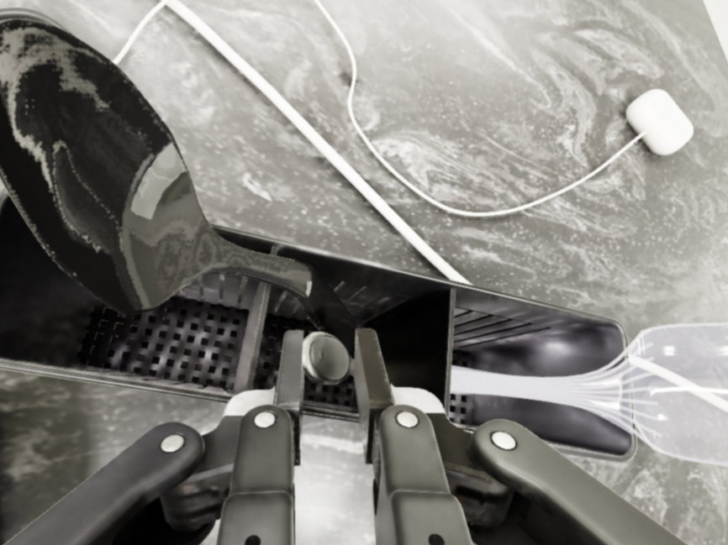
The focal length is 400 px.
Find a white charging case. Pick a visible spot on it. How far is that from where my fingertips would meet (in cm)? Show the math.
Where the fingertips would meet: pixel (328, 353), depth ≈ 13.5 cm
White charging case: pixel (667, 131), depth ≈ 35.9 cm
Forward = object depth - fingertip depth = 35.9 - 13.5 = 22.4 cm
Right of the fingertips ≈ 31.2 cm
Down from the fingertips ≈ -16.5 cm
Total distance = √(forward² + right² + down²) = √(22.4² + 31.2² + (-16.5)²) = 41.8 cm
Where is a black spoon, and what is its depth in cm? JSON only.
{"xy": [146, 214], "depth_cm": 12.2}
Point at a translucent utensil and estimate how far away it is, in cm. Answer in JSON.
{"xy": [693, 394], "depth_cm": 16.0}
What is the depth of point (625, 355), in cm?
17.4
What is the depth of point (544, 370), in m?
0.217
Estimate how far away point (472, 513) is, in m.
0.088
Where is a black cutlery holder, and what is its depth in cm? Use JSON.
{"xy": [18, 306], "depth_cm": 15.1}
